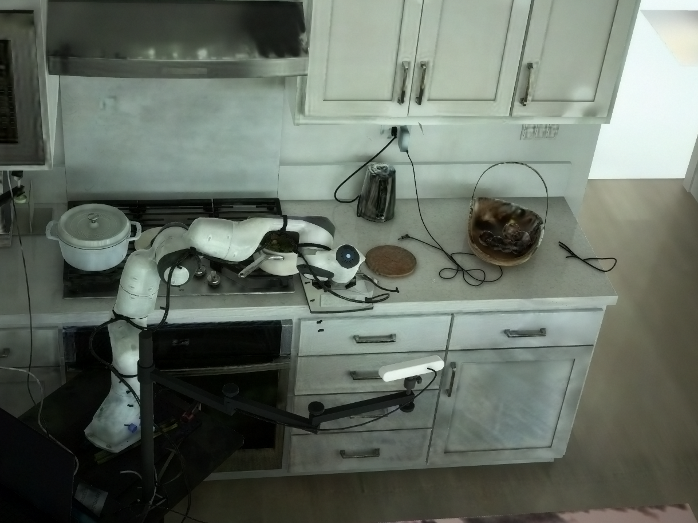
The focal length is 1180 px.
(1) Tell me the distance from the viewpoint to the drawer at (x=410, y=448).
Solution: About 4.45 m.
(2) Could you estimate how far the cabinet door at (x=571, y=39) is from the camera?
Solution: About 3.87 m.
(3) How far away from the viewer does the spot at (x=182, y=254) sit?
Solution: About 3.22 m.
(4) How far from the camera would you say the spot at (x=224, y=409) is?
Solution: About 3.06 m.
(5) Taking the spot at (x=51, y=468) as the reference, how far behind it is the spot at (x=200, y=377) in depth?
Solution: About 0.91 m.
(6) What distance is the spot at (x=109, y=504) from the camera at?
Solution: About 3.31 m.
